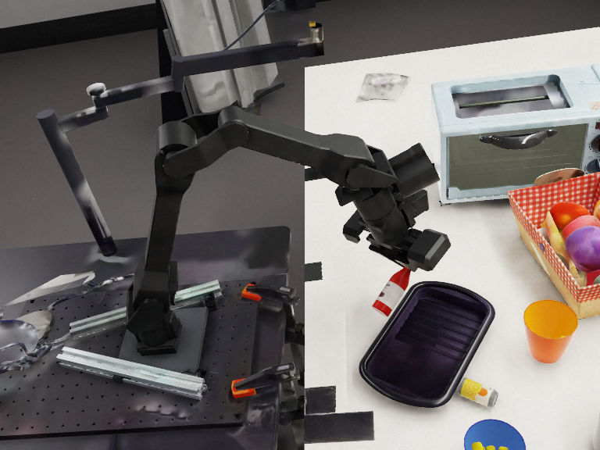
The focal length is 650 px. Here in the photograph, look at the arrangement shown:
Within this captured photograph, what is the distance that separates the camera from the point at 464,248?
1237mm

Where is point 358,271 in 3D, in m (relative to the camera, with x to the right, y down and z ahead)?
(0.111, 0.089, 1.233)

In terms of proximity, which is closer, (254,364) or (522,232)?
(254,364)

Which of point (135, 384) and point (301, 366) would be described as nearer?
point (135, 384)

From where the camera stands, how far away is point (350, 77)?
1814 mm

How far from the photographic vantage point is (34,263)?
1349mm

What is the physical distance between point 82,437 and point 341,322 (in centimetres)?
46.2

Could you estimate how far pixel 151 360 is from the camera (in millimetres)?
1070

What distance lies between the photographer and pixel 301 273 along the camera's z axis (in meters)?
2.31

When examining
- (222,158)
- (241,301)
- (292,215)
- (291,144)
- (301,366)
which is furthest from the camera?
(222,158)

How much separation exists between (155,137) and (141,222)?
6.146ft

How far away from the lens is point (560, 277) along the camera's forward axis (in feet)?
3.49

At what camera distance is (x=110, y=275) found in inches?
50.65

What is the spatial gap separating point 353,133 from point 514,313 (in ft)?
2.18

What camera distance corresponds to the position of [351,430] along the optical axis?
0.98 metres

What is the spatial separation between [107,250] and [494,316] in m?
0.76

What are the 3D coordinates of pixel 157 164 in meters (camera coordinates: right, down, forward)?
(-0.185, -0.079, 0.841)
